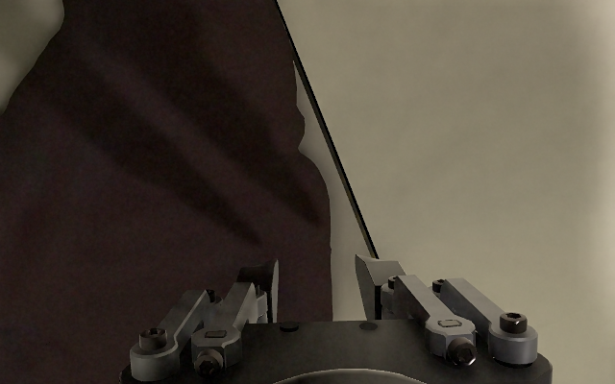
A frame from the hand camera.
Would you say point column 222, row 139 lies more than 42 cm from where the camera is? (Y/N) N
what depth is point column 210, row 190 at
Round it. Approximately 23 cm.
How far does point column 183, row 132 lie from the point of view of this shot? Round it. Depth: 22 cm.
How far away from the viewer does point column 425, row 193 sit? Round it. It's 24 cm away.
